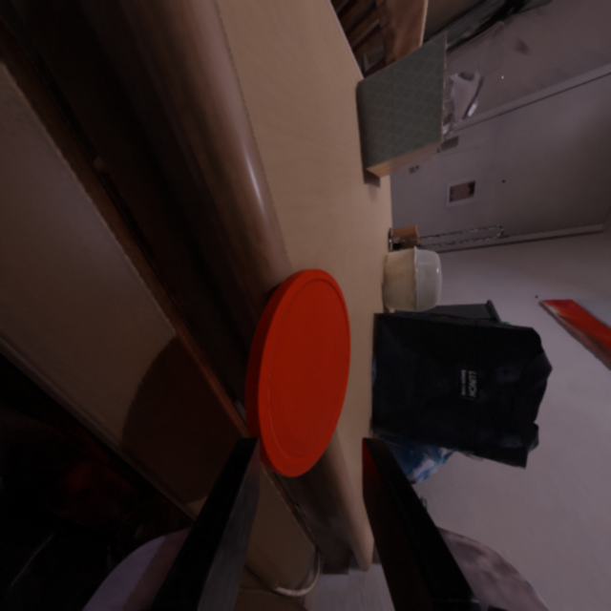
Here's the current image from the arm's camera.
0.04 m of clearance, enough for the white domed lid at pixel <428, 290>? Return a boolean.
False
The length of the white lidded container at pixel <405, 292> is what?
0.179 m.
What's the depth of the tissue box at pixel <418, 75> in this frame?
0.275 m.
